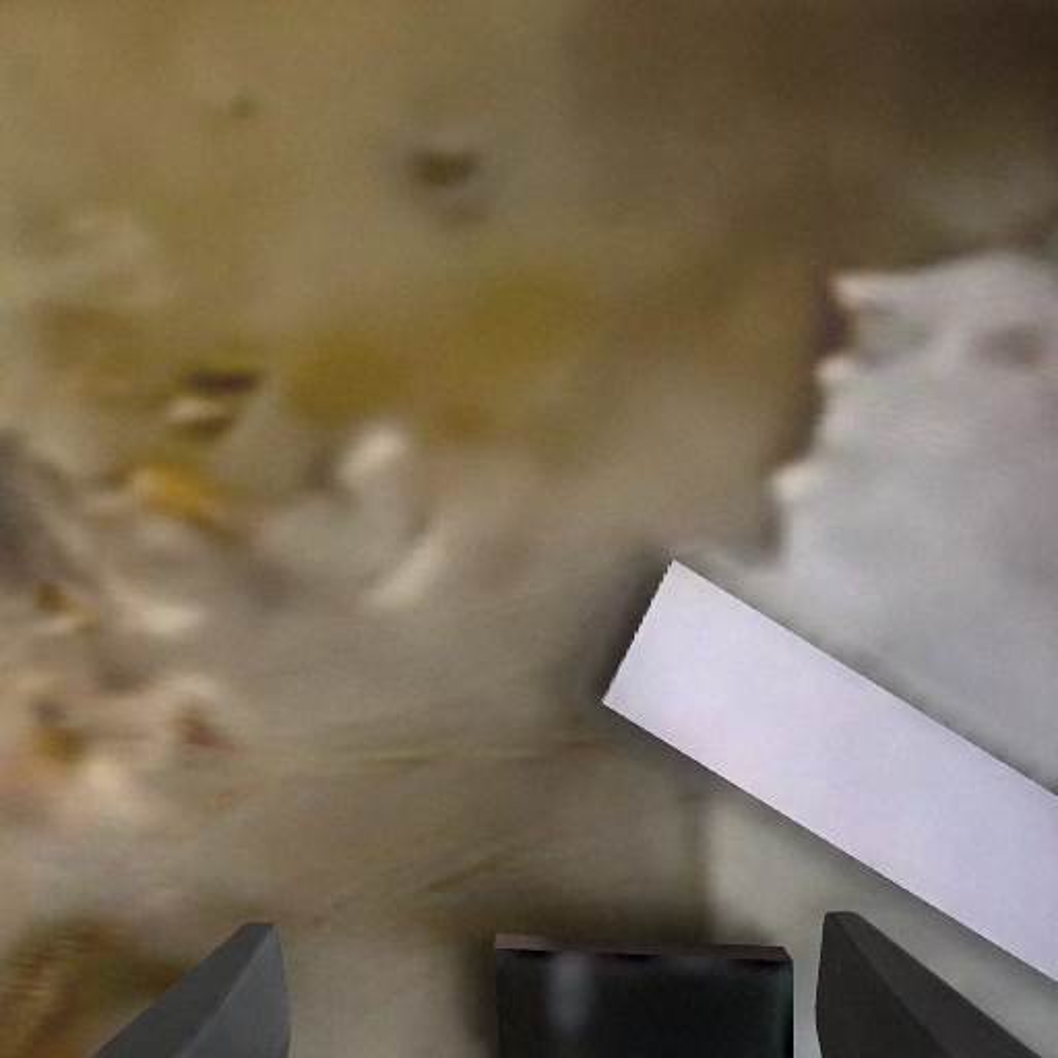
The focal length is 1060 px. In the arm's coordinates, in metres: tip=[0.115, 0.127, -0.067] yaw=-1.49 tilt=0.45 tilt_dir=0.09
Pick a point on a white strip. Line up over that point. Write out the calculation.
White strip: at (827, 747)
Going straight down, the gripper lands at: (550, 917)
Offset right in the picture ≈ 0.031 m
Offset up in the picture ≈ 0.020 m
Picture right, in the arm's axes = (cos(yaw), sin(yaw)) = (cos(-1.49), sin(-1.49)) = (0.081, -0.997)
Picture up, in the arm's axes = (-sin(yaw), cos(yaw)) = (0.997, 0.081)
Move = offset right * picture right + offset up * picture up = 0.031 * (0.081, -0.997) + 0.020 * (0.997, 0.081) = (0.022, -0.029) m
New position = tip + move = (0.115, 0.127) + (0.022, -0.029) = (0.137, 0.098) m
Distance to move = sqrt(0.022^2 + (-0.029)^2) = 0.036 m
Lined up before the move (within 0.02 m)? 0.036 >= 0.02, so no
